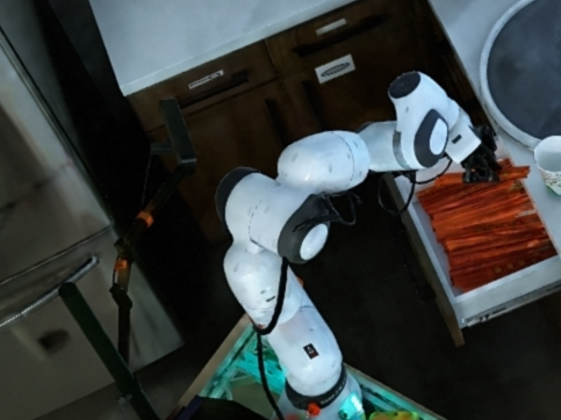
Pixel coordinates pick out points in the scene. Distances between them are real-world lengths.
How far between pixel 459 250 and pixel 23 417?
1.396 m

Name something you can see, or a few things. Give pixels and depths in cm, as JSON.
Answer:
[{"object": "closed drawer", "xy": [209, 91], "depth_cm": 379.0}]

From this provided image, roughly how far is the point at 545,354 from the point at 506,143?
0.866 m

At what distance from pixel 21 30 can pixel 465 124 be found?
1034 millimetres

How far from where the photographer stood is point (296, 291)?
280.5cm

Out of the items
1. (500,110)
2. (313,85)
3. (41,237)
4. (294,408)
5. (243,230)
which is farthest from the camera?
(313,85)

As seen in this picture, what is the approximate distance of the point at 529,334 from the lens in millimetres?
4058

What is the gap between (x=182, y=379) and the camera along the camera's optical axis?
13.871 ft

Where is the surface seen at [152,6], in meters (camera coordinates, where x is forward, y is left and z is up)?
(3.787, 0.308, 0.492)

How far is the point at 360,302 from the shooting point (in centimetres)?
422.4

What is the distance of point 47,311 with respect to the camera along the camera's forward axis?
12.550 ft

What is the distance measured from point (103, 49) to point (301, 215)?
6.449 ft

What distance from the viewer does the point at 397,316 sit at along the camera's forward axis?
4176 mm

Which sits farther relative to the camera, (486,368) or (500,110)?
(486,368)

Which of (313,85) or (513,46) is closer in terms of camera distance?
(513,46)

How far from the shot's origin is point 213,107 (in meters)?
3.836

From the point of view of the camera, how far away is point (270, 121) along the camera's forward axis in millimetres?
3950

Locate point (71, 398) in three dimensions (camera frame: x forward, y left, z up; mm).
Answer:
(4172, 555, -501)
